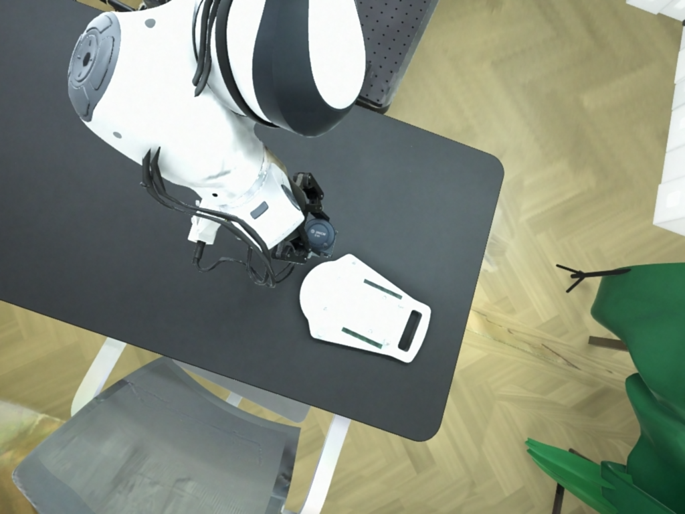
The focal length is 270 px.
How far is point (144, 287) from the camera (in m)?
0.569
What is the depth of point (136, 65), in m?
0.173
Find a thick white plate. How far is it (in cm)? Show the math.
Position in the image: (354, 314)
Edges: (301, 287), (428, 321)
Apparent size = sqrt((428 - 301)^2 + (321 - 287)^2) = 131 px
Actual size ≈ 28.1 cm
Depth = focal length * actual size / apparent size = 270 * 28.1 / 131 = 57.9 cm
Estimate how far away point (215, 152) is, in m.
0.230
